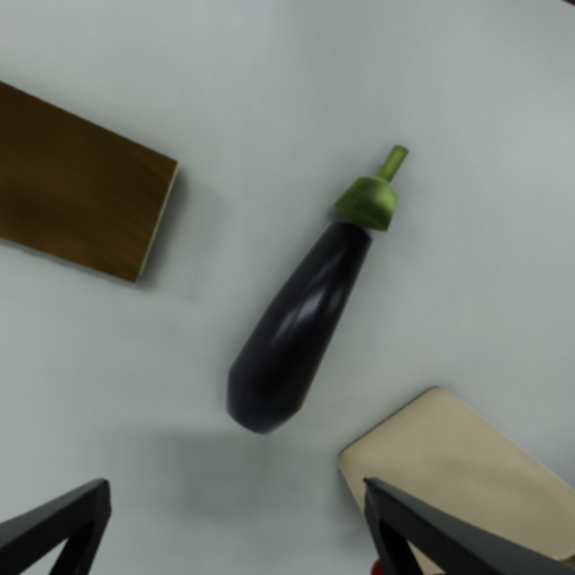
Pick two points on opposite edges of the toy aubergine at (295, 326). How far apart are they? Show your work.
Actual span: about 14.6 cm
Opposite edges: (246, 428), (367, 177)
Span in pixels = sqrt((367 - 246)^2 + (428 - 177)^2) = 279 px
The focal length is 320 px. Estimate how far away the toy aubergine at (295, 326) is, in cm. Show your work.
Distance from the camera = focal length * actual span / span in pixels = 320 * 14.6 / 279 = 16.7 cm
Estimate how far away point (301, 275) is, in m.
0.171
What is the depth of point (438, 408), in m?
0.222
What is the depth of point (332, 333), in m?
0.172
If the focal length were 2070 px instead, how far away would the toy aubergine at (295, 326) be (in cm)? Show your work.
Distance from the camera = focal length * actual span / span in pixels = 2070 * 14.6 / 279 = 108.3 cm
